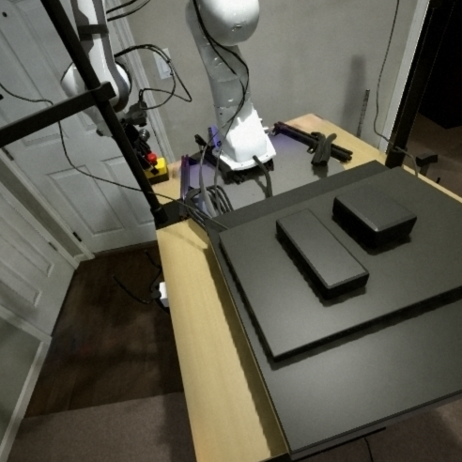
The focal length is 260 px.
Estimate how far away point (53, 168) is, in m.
1.729
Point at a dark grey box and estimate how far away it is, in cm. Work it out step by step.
Location: (359, 207)
Edge pixels: (357, 237), (387, 194)
Size in the image = √((387 − 357)² + (237 − 194)²) = 52 px
Actual size ≈ 8.4 cm
Depth = focal length × actual size / size in the image = 260 × 8.4 / 52 = 42.0 cm
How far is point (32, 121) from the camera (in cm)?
47.4
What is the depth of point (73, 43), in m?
0.456
